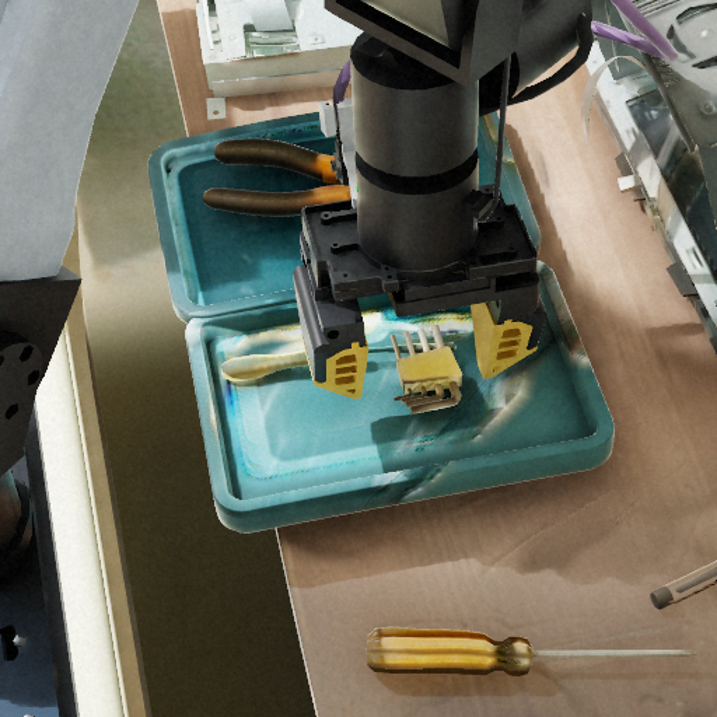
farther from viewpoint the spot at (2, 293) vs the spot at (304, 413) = the spot at (304, 413)
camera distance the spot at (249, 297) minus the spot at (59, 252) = 39.0 centimeters
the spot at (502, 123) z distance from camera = 85.7 centimeters
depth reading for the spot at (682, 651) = 90.7 centimeters
